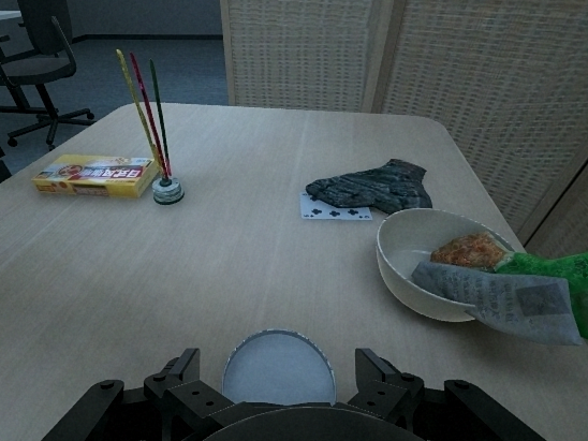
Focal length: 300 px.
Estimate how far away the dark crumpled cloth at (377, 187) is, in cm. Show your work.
Physical size ≈ 15.2 cm
Edge pixels: (314, 196), (421, 182)
Size in the image = sqrt((421 - 314)^2 + (196 - 182)^2) = 108 px
Depth = focal length * physical size / size in the image = 300 * 15.2 / 108 = 42.2 cm
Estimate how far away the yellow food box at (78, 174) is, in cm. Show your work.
Physical size ≈ 16.0 cm
Edge pixels: (38, 173), (153, 178)
Size in the image = sqrt((153 - 38)^2 + (178 - 173)^2) = 115 px
Depth = focal length * physical size / size in the image = 300 * 16.0 / 115 = 41.7 cm
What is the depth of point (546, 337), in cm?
16.9
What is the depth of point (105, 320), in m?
0.274
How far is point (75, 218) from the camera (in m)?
0.389
